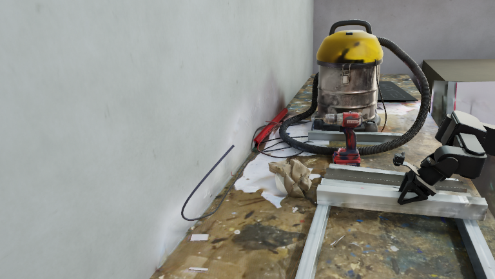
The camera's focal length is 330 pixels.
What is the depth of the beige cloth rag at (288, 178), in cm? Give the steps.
Physical size ≈ 13.6 cm
Opposite edges: (275, 182), (310, 173)
Size in pixels = sqrt((310 - 275)^2 + (182 - 173)^2) = 36 px
Depth = focal length * physical size / size in pixels = 330 * 13.6 / 36 = 124.7 cm
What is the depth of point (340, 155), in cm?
141.6
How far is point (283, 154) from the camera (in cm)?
158.1
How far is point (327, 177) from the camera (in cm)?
119.5
